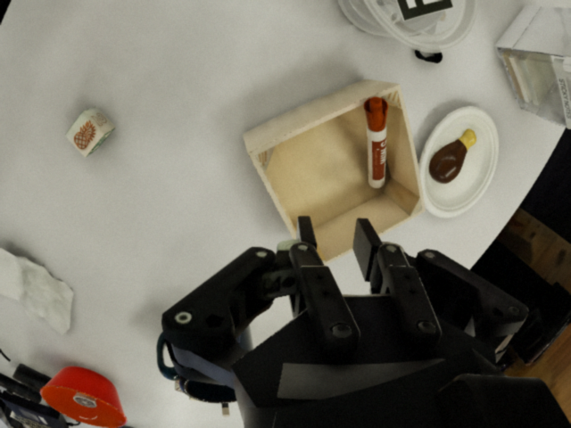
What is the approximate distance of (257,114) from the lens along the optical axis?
248 millimetres

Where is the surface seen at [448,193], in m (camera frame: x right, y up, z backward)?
(0.219, 0.028, -0.339)

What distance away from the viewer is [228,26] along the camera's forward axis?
204mm

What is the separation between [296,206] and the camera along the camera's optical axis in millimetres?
297

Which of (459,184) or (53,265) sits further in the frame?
(459,184)

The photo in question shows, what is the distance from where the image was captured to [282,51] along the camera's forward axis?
224 mm

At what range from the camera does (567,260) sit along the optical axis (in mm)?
1102

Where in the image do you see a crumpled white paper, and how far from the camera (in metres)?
(31,288), 0.255 metres

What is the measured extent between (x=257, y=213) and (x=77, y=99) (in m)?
0.218

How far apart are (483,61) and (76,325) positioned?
667 mm

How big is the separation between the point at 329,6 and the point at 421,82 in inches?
5.02

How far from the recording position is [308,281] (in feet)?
0.305

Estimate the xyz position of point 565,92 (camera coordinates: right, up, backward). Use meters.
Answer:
(0.310, 0.135, -0.184)

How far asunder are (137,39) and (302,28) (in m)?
0.146

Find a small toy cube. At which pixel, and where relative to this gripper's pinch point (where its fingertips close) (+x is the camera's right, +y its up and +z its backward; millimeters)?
(93,137), offset (-190, 75, -24)

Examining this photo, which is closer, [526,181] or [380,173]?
[380,173]

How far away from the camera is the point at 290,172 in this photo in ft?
0.909

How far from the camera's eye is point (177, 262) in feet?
1.004

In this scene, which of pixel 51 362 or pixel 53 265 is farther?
pixel 51 362
